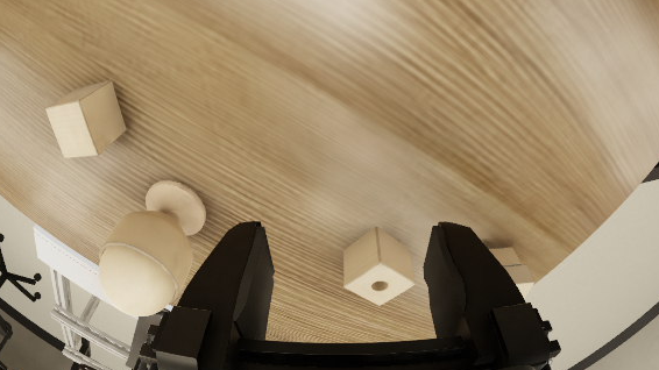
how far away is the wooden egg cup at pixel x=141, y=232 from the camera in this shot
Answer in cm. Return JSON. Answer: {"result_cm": 13.5}
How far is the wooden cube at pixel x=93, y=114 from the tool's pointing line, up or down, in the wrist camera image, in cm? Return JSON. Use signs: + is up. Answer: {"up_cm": 2.8}
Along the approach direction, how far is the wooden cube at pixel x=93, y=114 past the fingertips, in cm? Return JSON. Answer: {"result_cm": 5.0}
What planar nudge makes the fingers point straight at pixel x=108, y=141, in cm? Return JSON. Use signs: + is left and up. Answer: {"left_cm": 12.4, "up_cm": 1.1}
